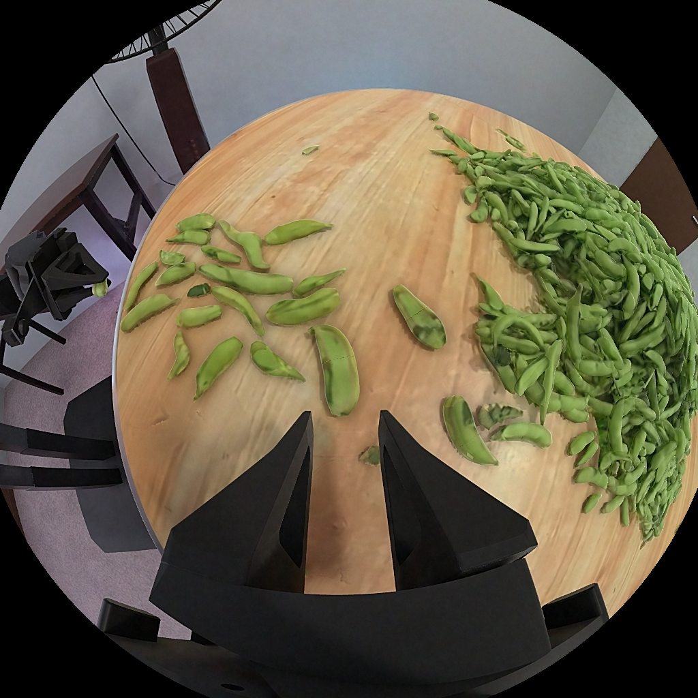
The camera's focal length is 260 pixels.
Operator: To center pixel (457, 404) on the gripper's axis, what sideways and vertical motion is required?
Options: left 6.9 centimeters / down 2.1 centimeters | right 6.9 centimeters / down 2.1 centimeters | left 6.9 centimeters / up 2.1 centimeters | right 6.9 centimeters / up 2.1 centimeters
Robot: right 6.9 centimeters / down 2.1 centimeters
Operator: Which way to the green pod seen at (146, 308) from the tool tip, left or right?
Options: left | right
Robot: left
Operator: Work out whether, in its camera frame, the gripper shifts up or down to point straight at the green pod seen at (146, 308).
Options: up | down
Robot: up
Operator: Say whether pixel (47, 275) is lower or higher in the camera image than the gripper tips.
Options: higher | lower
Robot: higher
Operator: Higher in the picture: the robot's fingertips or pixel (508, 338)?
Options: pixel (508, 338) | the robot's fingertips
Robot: pixel (508, 338)
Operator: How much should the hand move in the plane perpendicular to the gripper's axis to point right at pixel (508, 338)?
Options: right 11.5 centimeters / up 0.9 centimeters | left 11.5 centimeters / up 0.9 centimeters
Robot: right 11.5 centimeters / up 0.9 centimeters
